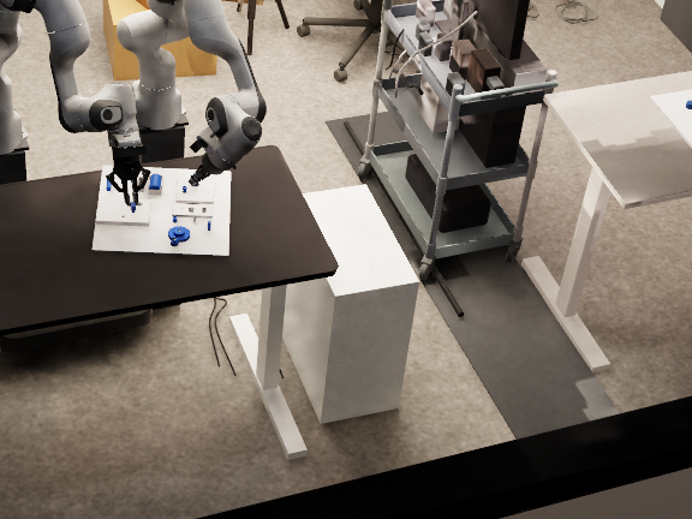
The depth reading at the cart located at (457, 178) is 5.3 meters.
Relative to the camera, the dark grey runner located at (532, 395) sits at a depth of 5.1 meters.
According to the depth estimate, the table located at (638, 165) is 4.8 meters from the camera.
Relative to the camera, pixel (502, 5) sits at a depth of 5.0 meters.
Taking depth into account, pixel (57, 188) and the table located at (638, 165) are 1.8 meters apart.
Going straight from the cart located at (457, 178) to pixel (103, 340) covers 1.3 meters.
